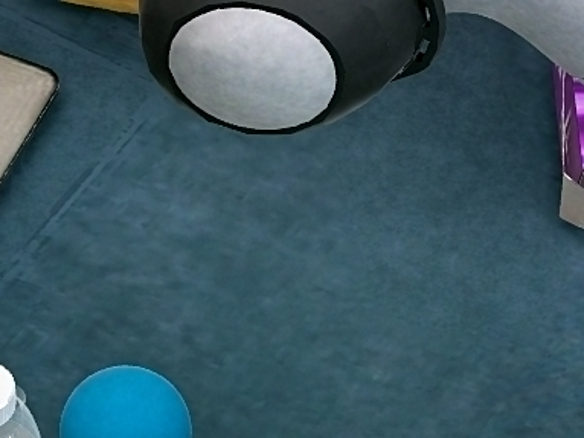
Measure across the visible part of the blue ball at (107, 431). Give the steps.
Actual span ≈ 6.5 cm
Opposite edges: (59, 431), (191, 431)
Span in pixels = 191 − 59 = 132 px
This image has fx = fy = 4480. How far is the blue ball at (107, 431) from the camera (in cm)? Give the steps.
Depth = focal length × actual span / span in pixels = 4480 × 6.5 / 132 = 220.6 cm
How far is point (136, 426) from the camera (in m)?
2.179
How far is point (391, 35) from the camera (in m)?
1.753
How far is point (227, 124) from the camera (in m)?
1.784
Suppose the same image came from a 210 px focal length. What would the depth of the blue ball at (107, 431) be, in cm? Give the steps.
Depth = focal length × actual span / span in pixels = 210 × 6.5 / 132 = 10.3 cm
